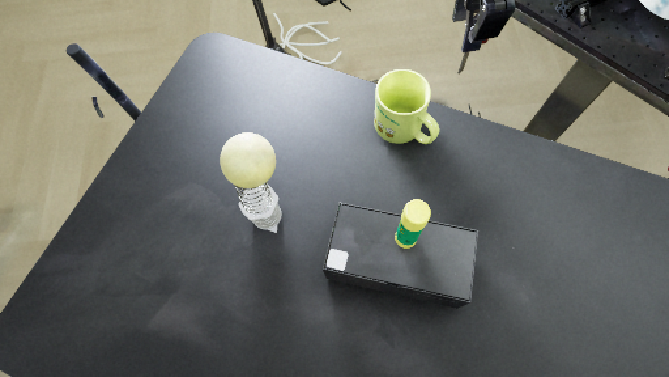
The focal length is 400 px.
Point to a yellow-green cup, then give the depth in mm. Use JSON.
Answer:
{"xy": [413, 96], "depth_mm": 688}

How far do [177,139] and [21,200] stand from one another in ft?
3.947

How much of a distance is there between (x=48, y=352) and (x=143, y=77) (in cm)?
137.4

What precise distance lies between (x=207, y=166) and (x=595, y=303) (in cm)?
65.0

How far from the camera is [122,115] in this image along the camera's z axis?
5.375 feet

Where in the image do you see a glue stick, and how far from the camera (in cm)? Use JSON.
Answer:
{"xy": [409, 241], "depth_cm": 52.1}

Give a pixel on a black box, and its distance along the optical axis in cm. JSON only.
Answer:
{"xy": [455, 248], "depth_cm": 55.2}

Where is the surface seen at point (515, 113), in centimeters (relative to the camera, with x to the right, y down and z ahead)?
(70.1, -29.1, 155.0)

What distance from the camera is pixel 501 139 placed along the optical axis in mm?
695

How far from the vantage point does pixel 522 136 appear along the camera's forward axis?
2.279ft

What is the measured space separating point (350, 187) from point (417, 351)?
0.271 meters

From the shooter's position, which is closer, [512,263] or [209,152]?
[512,263]

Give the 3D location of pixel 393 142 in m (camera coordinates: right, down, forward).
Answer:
(0.103, -0.081, 0.696)

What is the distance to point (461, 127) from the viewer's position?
707 millimetres

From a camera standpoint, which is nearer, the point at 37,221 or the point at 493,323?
the point at 493,323

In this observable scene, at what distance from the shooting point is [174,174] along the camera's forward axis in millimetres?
701

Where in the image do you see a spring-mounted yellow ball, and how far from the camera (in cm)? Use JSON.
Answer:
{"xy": [248, 157], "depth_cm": 50.0}

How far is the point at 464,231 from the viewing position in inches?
22.05

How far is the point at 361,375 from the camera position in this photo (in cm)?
56.7

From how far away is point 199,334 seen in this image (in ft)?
1.964
